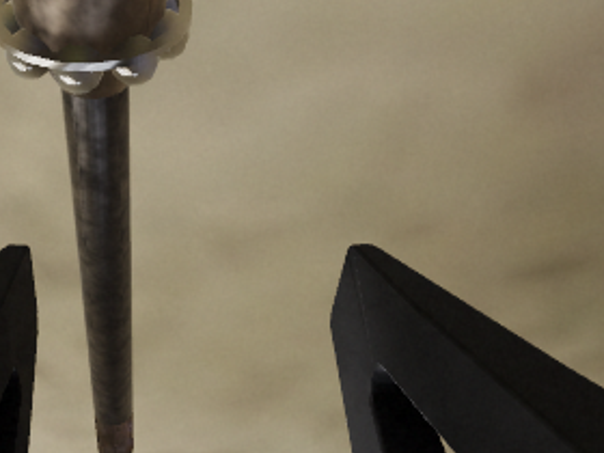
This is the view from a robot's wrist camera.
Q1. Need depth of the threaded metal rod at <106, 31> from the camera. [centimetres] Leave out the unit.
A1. 6.8

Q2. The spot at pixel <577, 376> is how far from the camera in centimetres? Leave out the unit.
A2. 5.7

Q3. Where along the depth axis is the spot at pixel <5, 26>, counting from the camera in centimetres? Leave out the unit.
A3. 6.9

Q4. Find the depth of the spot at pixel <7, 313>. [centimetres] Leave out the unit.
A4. 6.0

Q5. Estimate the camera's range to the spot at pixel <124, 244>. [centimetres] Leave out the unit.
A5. 10.4

